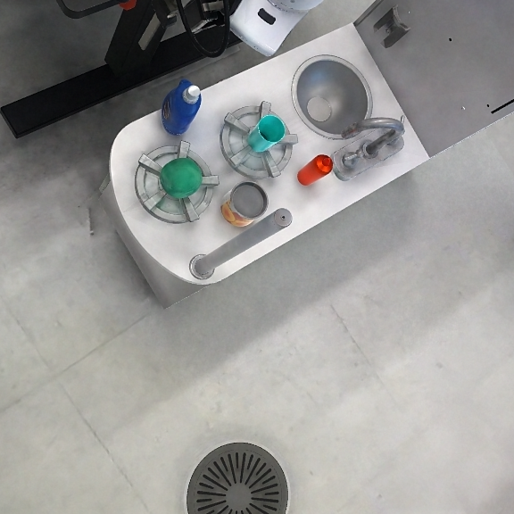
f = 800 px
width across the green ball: 0.06 metres
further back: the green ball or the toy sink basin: The toy sink basin
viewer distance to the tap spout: 1.31 metres
